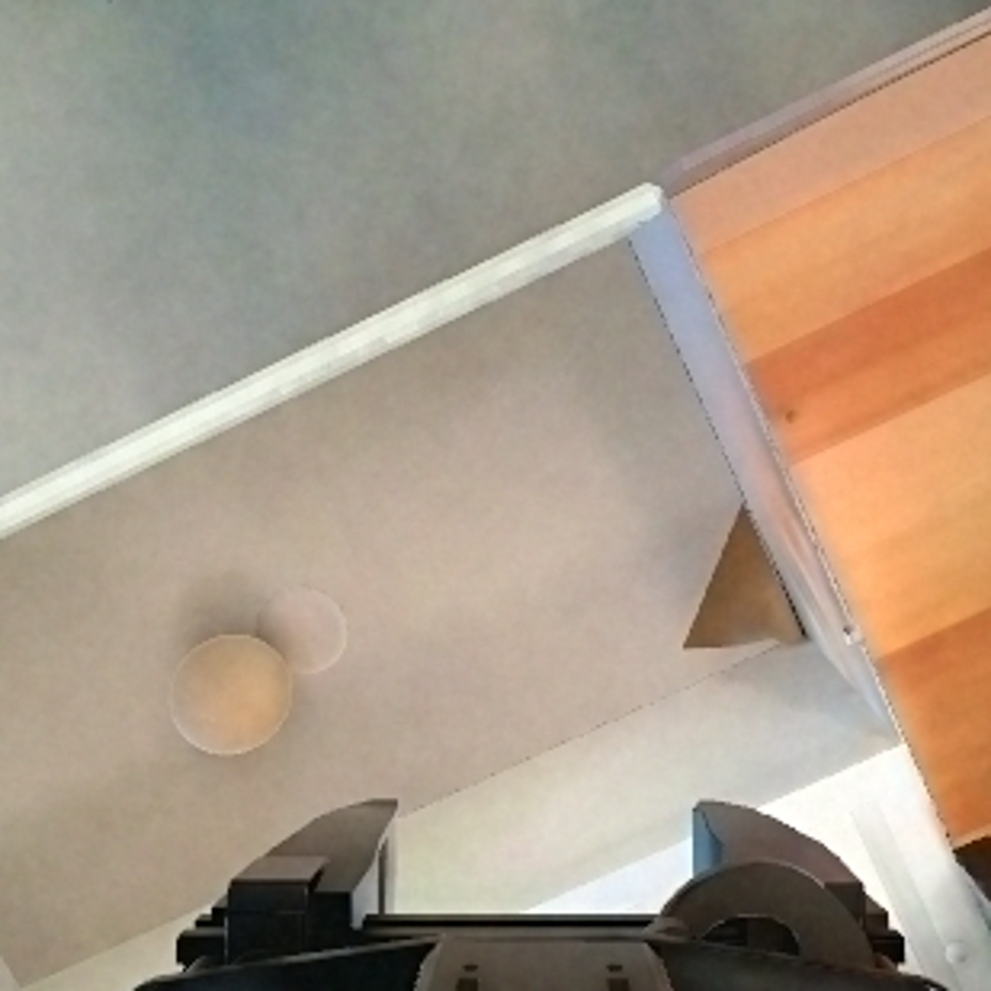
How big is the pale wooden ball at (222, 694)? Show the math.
Physical size ≈ 3.9 cm
Edges: (170, 694), (291, 694)
Size in the image = 291 − 170 = 121 px
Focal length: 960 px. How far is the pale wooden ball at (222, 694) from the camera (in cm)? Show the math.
Distance = focal length × physical size / size in the image = 960 × 3.9 / 121 = 30.9 cm
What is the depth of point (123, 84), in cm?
74.7
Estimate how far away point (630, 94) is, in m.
0.76
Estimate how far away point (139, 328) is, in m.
0.78
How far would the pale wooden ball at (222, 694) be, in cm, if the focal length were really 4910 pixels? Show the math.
Distance = focal length × physical size / size in the image = 4910 × 3.9 / 121 = 158.3 cm
